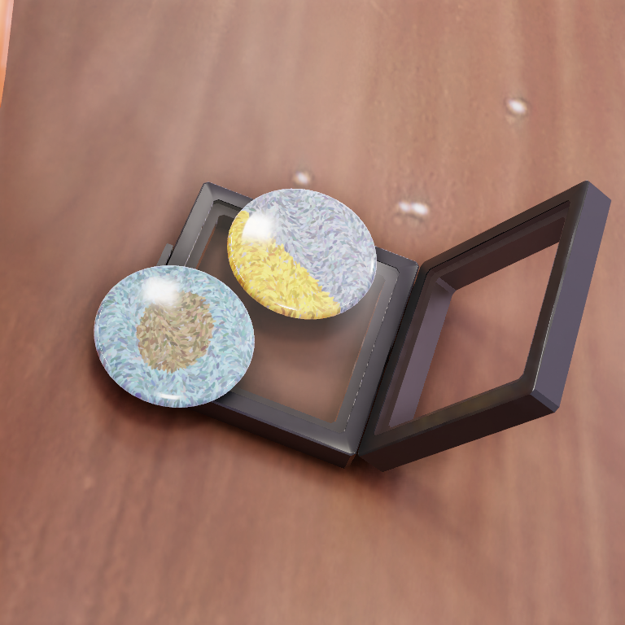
What depth would a depth sensor at the camera report for the spot at x=582, y=114? A rough figure will do. -> 48 centimetres
Checking: how far is the spot at x=582, y=114 from the round yellow-gray brooch at x=315, y=278? A rough figure will do. -> 13 centimetres
depth check: the spot at x=136, y=324 beyond the spot at x=506, y=50? (Y/N) -> N
In this picture, how far from the camera is the spot at x=395, y=434? A rough figure will do. -> 38 centimetres
Find the real distance, not the image one, between the spot at x=506, y=50 and the spot at x=80, y=168. A rough figure will do. -> 15 centimetres
Give me the range from the camera to the spot at x=116, y=210. A rough figure will do. -> 43 centimetres
What's the distance from my viewpoint to the round yellow-gray brooch at x=315, y=278? A rough figure will do. -> 41 centimetres
